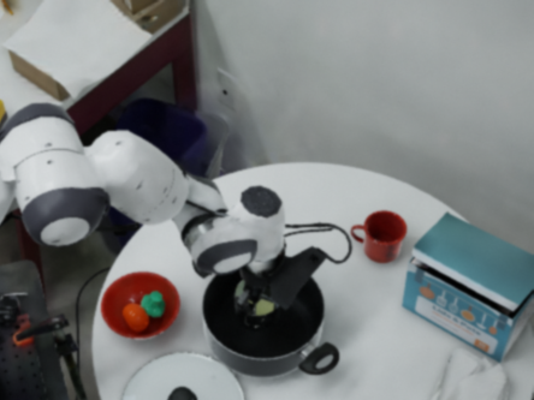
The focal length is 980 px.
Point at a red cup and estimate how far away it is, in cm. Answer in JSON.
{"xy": [389, 233], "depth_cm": 214.3}
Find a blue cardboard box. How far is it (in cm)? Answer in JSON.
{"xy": [458, 267], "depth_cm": 185.9}
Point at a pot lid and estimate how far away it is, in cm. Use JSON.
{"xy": [193, 387], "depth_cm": 190.2}
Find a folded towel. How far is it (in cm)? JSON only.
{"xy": [457, 370], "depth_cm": 191.7}
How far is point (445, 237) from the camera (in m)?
1.917
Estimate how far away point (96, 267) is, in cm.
303.0
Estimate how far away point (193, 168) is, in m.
3.054
